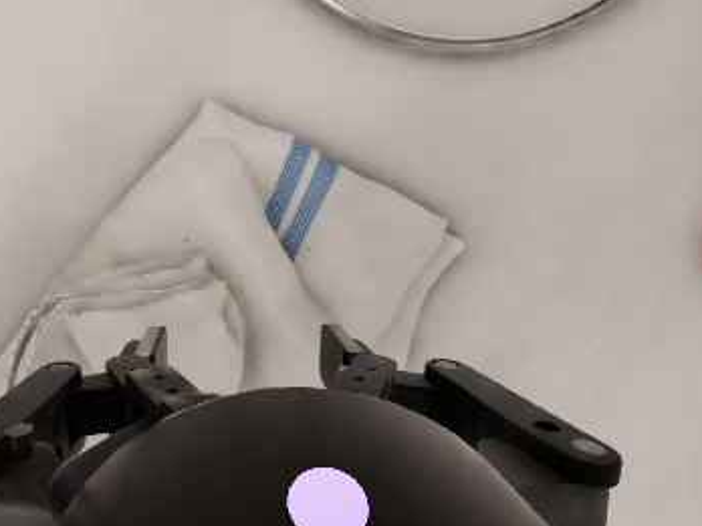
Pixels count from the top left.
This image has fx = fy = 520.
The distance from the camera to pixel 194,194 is twenty-three centimetres.
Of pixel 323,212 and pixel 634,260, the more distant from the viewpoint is pixel 634,260.
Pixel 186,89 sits twenty-four centimetres from the camera.
